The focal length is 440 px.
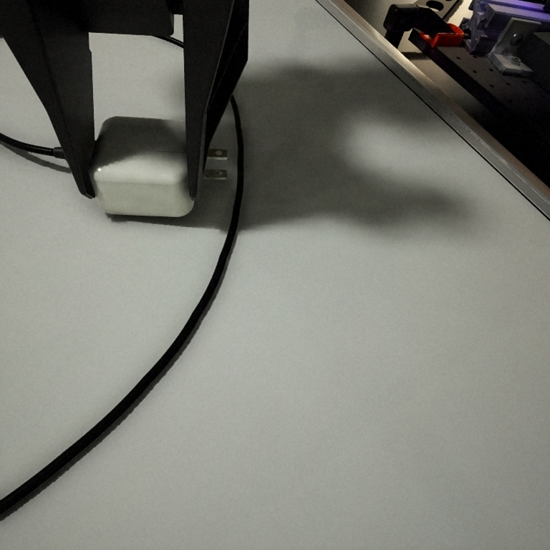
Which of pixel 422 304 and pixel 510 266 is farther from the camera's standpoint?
pixel 510 266

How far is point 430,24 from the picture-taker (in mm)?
446

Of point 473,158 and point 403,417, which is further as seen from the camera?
point 473,158

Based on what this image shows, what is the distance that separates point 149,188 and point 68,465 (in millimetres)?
115

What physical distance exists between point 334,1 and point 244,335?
0.40 metres

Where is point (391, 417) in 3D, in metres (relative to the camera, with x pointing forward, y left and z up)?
(0.179, -0.047, -0.058)

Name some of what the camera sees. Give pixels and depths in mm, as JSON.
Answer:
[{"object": "black charger cable", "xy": [80, 443], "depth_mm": 148}, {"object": "white charger", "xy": [146, 160], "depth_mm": 197}]

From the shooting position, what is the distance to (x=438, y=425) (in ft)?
0.59

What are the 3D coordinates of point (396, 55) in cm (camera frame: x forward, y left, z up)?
(40.0, -11.0, 19.9)

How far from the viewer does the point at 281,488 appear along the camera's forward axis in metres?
0.16

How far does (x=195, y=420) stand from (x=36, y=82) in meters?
0.14

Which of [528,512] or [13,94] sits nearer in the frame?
[528,512]

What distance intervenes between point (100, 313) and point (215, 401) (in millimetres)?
60

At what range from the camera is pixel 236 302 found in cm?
19.8

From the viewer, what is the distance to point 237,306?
19.7cm

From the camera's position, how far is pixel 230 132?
0.888ft

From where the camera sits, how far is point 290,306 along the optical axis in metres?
0.20

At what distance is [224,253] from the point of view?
0.21 metres
